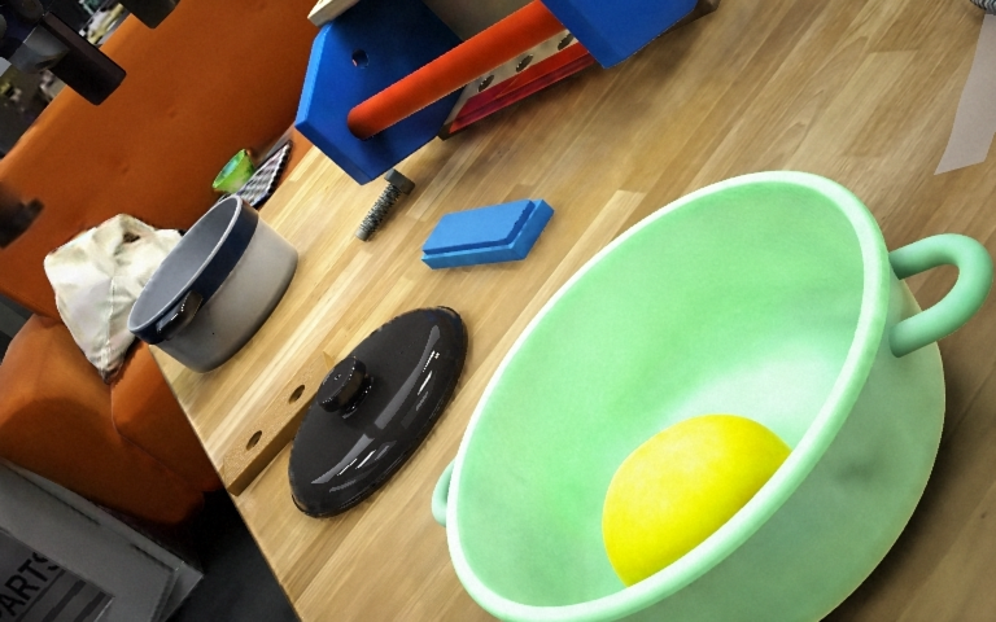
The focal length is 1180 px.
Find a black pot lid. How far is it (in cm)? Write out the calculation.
Location: (400, 380)
Edges: (299, 509), (449, 308)
Size in the image = √((449 - 299)² + (509 - 308)²) = 251 px
Actual size ≈ 12.2 cm
Depth = focal length × actual size / size in the image = 1180 × 12.2 / 251 = 57.4 cm
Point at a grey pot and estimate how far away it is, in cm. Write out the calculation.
Location: (189, 309)
Edges: (165, 352), (268, 224)
Size in the image = √((268 - 165)² + (352 - 224)²) = 164 px
Actual size ≈ 11.6 cm
Depth = focal length × actual size / size in the image = 1180 × 11.6 / 164 = 83.5 cm
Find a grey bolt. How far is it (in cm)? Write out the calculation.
Location: (403, 183)
Edges: (361, 239), (404, 175)
Size in the image = √((404 - 361)² + (239 - 175)²) = 77 px
Actual size ≈ 5.1 cm
Depth = focal length × actual size / size in the image = 1180 × 5.1 / 77 = 78.2 cm
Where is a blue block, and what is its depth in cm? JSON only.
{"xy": [514, 235], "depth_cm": 58.6}
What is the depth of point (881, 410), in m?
0.284
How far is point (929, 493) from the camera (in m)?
0.311
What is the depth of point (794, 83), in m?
0.501
